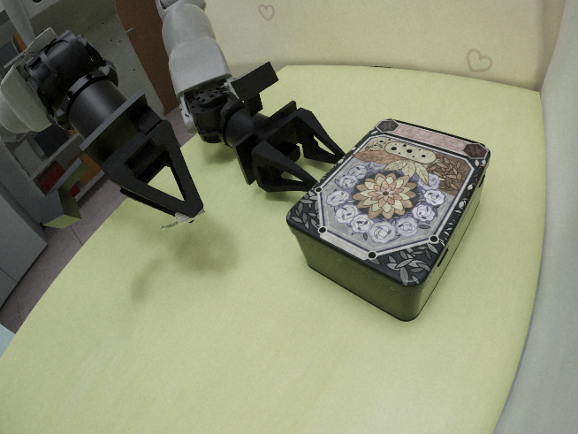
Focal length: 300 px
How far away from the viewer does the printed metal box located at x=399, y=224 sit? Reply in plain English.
I'd estimate 21.0cm.
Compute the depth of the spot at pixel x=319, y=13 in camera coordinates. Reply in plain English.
I'd say 55.1cm.
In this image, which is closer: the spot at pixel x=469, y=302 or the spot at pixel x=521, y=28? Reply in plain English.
The spot at pixel x=469, y=302 is closer.
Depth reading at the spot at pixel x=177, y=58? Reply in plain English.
Looks like 42.0cm.
